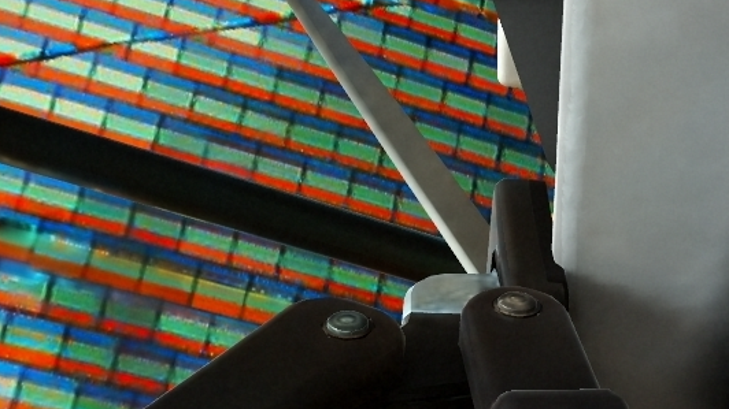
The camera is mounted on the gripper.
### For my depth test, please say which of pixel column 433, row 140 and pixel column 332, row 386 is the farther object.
pixel column 433, row 140

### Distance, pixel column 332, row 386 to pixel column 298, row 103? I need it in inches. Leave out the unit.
36.1

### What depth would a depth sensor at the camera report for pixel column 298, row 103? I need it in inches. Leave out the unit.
39.9

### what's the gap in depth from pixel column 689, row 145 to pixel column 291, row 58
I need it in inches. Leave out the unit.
35.6

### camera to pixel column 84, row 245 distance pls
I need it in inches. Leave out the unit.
36.2

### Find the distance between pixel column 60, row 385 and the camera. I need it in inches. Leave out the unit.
34.6

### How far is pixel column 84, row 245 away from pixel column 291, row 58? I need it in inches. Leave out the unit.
10.1

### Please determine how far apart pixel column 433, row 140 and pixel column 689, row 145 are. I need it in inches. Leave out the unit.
36.1

